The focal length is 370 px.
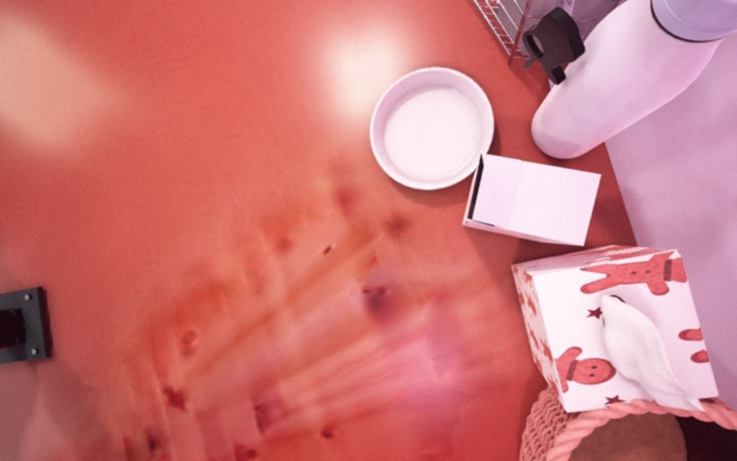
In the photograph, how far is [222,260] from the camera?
0.510 meters

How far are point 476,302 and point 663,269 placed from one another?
18.9 centimetres

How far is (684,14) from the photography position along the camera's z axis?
17.3 cm

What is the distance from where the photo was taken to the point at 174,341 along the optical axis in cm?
52.6

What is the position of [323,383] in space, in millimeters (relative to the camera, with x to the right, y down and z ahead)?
(-58, 198, 474)

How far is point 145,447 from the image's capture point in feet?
1.754

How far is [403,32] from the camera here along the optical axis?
456 mm

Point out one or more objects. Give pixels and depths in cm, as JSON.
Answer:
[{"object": "black clip", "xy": [548, 37], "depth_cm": 25.5}, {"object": "white carton", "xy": [513, 188], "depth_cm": 28.8}, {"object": "round dish", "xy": [444, 111], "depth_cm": 43.8}, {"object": "white bottle", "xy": [621, 68], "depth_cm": 22.6}, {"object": "white tissue", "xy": [653, 357], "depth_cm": 23.5}]

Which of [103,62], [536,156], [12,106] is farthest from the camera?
[12,106]

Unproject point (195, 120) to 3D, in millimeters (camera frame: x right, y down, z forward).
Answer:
(-247, -156, 522)

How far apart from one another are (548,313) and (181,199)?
1.592 feet

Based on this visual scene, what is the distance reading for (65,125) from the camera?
22.63 inches

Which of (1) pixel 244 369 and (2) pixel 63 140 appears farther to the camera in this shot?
(2) pixel 63 140

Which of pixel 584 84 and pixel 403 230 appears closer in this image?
pixel 584 84

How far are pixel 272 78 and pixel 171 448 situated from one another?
54.0cm

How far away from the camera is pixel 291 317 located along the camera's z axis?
19.11 inches

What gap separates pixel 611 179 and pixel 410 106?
9.44 inches

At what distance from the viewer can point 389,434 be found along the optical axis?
17.89 inches
